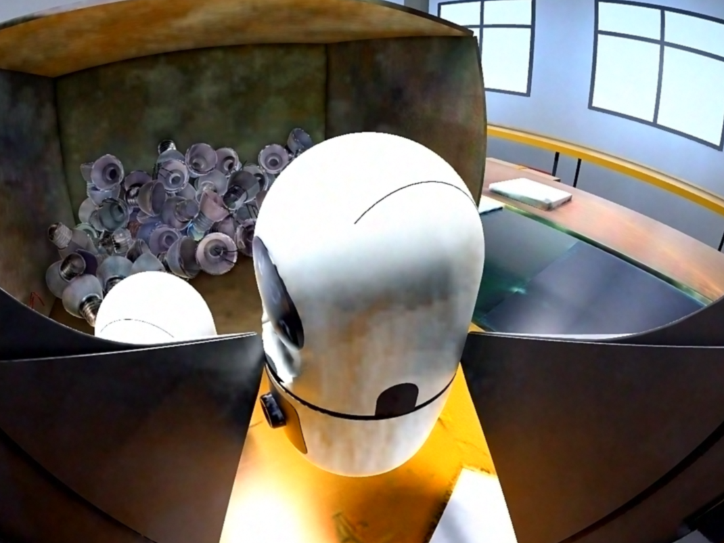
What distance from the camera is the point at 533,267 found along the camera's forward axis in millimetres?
461

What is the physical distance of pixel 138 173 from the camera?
40.1 cm

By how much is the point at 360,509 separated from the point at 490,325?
0.750ft

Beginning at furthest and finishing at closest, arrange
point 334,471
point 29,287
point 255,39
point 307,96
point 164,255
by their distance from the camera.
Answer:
point 307,96
point 255,39
point 164,255
point 29,287
point 334,471

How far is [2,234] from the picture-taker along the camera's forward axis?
0.621ft

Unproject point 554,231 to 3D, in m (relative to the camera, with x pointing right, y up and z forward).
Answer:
(0.372, 0.076, 0.599)

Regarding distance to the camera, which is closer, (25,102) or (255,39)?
(25,102)

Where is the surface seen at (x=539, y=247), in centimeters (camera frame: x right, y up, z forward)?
(29.5, 3.9, 52.7)

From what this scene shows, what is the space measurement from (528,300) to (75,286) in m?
0.487

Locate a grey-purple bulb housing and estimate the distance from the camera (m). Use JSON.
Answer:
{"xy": [140, 199], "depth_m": 0.360}

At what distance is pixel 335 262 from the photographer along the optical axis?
70mm

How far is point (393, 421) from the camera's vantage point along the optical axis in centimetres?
9.2

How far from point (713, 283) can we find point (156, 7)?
0.881m

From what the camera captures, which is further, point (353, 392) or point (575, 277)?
point (575, 277)

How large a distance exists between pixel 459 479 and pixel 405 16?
1.103 feet

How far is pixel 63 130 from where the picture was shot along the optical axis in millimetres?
333

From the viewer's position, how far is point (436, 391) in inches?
3.75

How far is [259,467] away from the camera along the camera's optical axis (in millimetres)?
184
